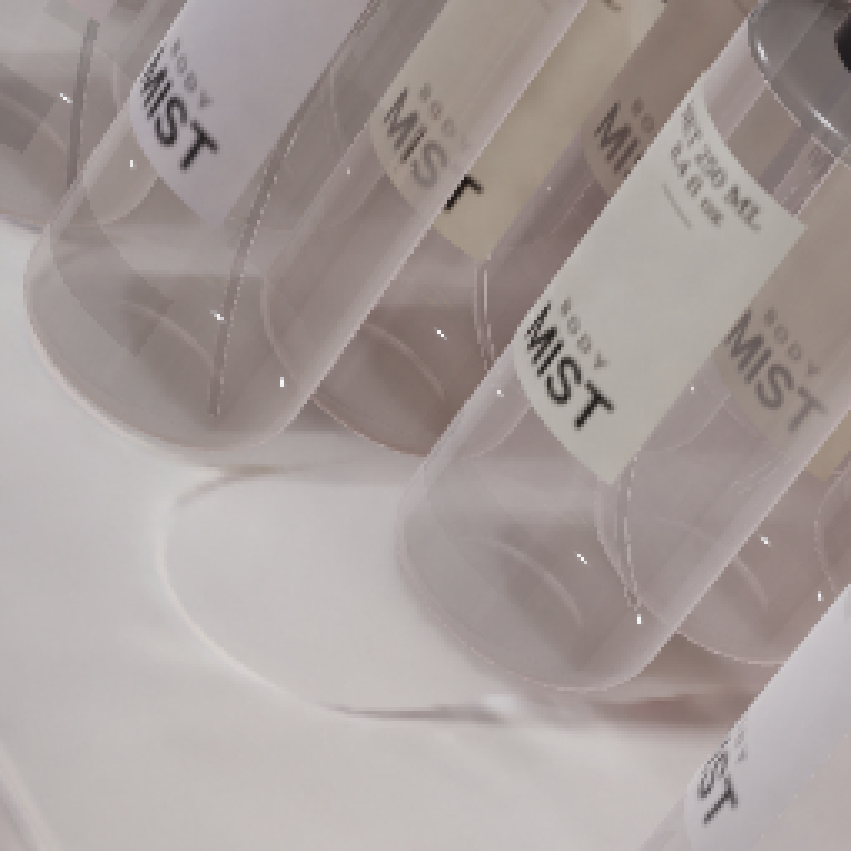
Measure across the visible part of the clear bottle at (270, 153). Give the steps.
Real size ~ 5.4 cm
Opposite edges: (145, 66), (413, 252)
Size in pixels = sqrt((413 - 145)**2 + (252 - 66)**2) = 326 px
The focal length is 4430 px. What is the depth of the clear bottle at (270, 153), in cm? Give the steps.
Depth = focal length * real size / size in pixels = 4430 * 5.4 / 326 = 73.4 cm
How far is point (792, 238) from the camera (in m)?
0.728
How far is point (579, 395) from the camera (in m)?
0.753
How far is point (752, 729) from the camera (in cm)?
68.9
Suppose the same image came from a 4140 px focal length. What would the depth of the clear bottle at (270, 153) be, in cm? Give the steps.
Depth = focal length * real size / size in pixels = 4140 * 5.4 / 326 = 68.6 cm
